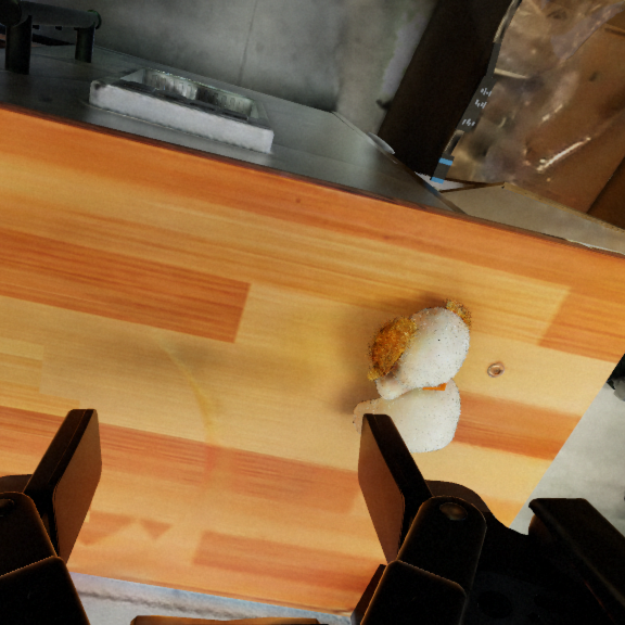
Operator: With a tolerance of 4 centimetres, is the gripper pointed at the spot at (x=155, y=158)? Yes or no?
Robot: No
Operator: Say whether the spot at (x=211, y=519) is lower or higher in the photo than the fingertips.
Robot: Lower
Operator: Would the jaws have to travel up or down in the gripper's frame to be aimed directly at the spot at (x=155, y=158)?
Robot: Up
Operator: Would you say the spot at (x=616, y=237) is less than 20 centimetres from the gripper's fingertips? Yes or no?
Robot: No
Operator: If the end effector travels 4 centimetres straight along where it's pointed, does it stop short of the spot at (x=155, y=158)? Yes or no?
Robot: Yes
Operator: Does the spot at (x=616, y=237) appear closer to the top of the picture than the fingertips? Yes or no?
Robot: Yes
